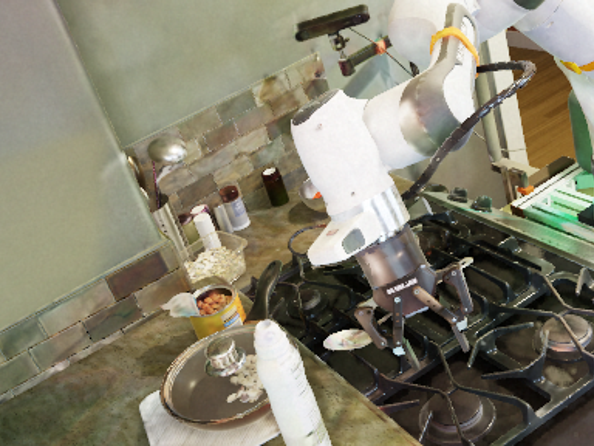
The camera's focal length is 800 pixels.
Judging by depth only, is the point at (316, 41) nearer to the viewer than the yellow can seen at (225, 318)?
no

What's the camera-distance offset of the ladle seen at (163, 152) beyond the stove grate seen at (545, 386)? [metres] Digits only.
0.57

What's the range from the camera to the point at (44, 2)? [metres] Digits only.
1.14

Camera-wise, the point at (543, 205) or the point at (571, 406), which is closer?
point at (571, 406)

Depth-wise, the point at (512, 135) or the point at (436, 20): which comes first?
point at (436, 20)

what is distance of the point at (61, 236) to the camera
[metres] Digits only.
1.25

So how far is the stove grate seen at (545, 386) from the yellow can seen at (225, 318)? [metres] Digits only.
0.48

